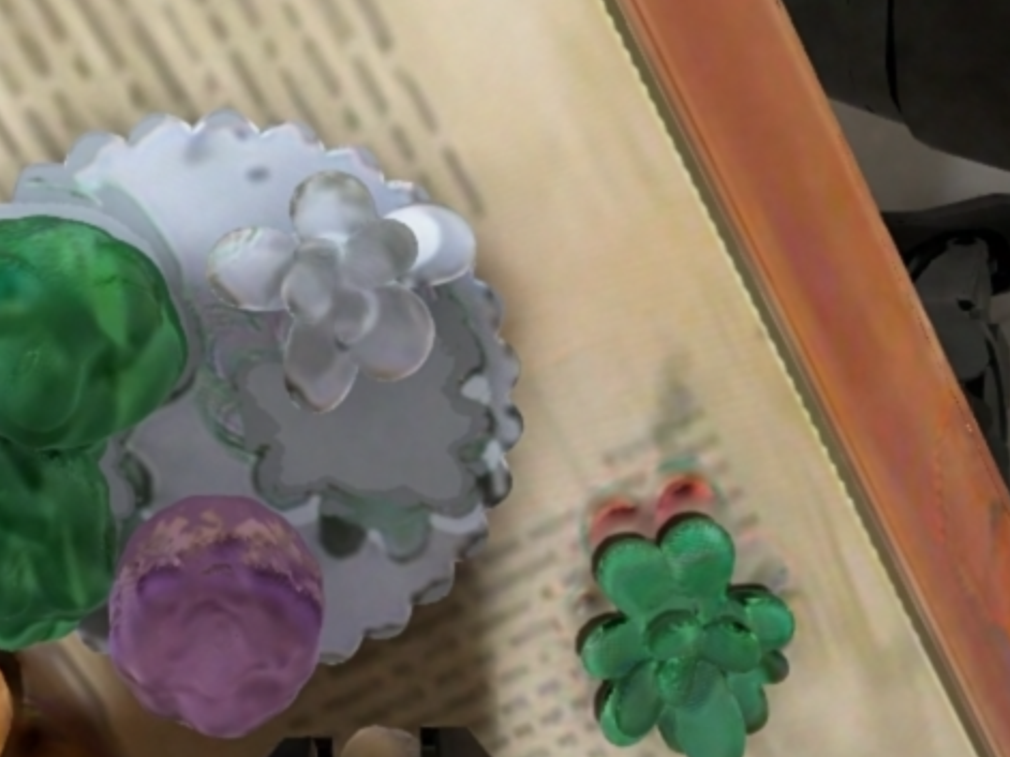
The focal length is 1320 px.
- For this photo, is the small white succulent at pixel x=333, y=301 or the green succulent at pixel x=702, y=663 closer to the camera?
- Pretty sure it's the small white succulent.
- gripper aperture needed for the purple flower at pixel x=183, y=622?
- I'd estimate 0.024 m.
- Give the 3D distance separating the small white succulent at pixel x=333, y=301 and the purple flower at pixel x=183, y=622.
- About 0.039 m apart.
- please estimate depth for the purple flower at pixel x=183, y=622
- Around 0.143 m.
